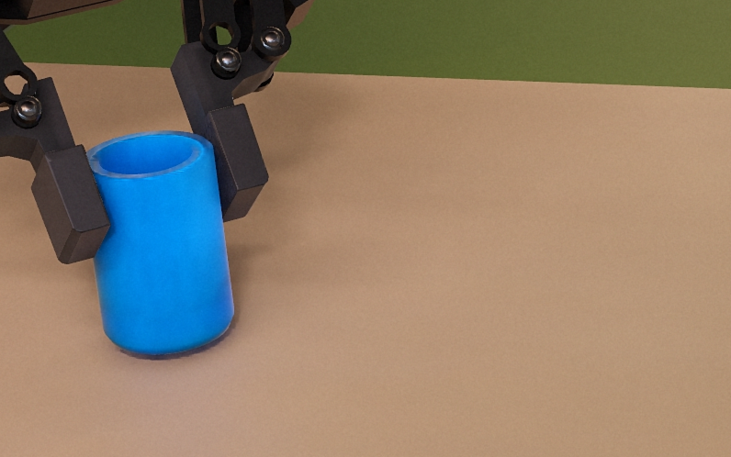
How far back from the lens is point [103, 302], in cm? I'd estimate 53.0 centimeters.
how far away is point [201, 321] from the camera in this shot
Use cm. The depth is 52.7 centimeters.
Measure the straight-line distance from point [219, 173] to point [103, 302]. Use cm. They're about 3.4 centimeters apart.
What's the distance to point [18, 138] from the camera position, in cm? Maybe 51.8 centimeters.
